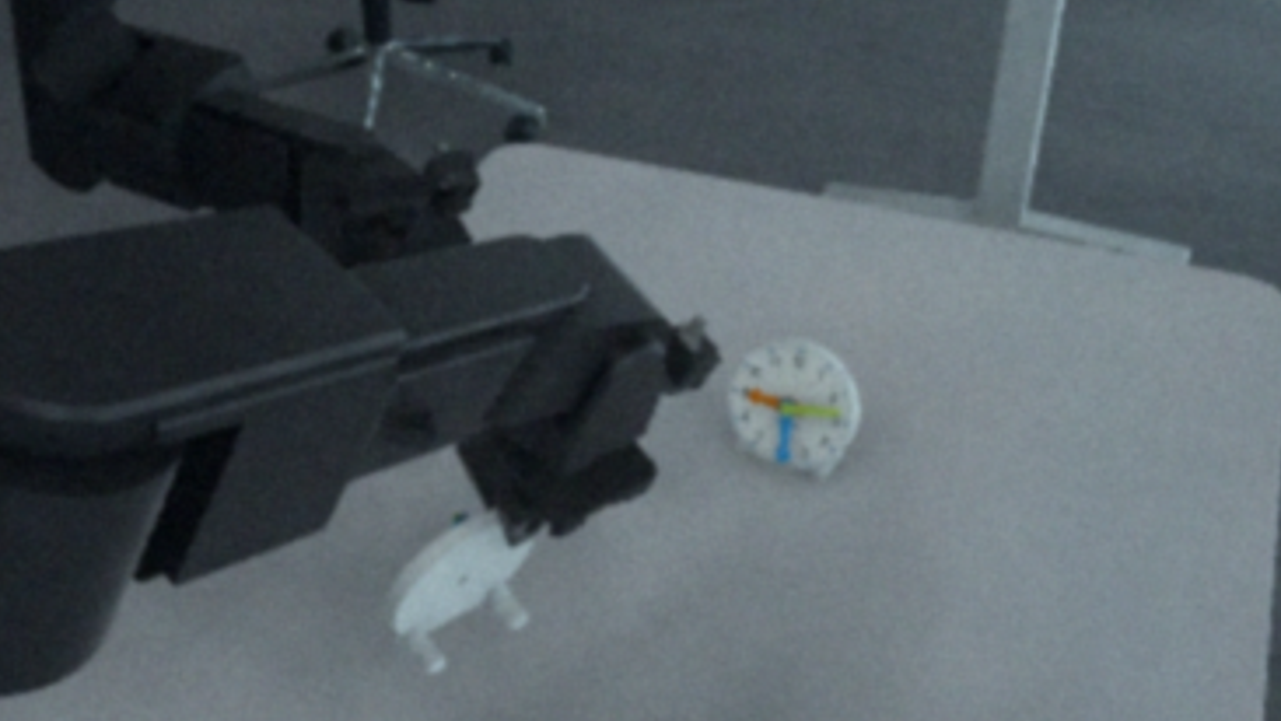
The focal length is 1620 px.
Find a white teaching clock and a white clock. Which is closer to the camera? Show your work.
White teaching clock: at (785, 407), depth ≈ 112.0 cm
White clock: at (456, 558), depth ≈ 84.4 cm
Comparison: 84.4 < 112.0
Answer: white clock
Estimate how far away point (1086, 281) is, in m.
1.326
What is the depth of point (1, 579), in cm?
46.5
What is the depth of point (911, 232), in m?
1.400
